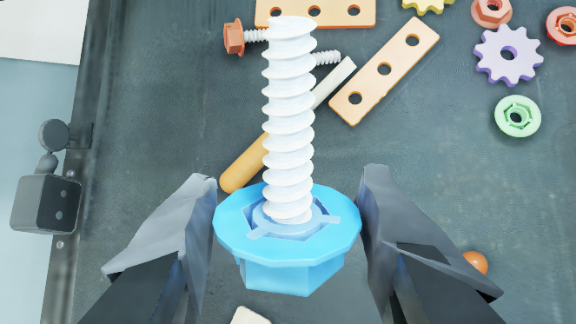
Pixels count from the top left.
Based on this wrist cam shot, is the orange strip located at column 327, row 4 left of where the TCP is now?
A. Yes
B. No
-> B
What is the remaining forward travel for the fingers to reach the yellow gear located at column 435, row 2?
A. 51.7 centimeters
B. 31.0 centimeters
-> B
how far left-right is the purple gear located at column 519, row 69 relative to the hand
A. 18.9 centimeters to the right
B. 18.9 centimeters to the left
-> A
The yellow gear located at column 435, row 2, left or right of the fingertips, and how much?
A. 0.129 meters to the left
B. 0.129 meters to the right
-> B
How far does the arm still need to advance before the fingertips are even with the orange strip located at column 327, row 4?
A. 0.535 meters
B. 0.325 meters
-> B
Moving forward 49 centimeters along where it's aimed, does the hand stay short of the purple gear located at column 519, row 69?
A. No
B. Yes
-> A
